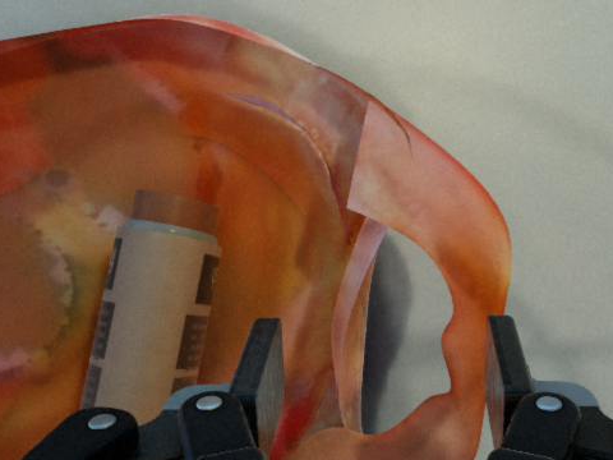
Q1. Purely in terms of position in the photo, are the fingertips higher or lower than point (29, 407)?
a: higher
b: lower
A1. a

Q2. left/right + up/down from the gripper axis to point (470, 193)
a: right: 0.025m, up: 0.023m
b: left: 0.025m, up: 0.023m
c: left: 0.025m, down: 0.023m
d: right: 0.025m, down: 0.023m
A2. a

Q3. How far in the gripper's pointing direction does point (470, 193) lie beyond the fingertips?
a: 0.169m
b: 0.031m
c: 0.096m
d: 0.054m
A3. d

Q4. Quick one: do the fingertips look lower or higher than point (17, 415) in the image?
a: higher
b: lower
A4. a

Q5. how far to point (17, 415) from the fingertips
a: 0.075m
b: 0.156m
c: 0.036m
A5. b

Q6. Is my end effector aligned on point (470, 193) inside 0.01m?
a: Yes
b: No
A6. b

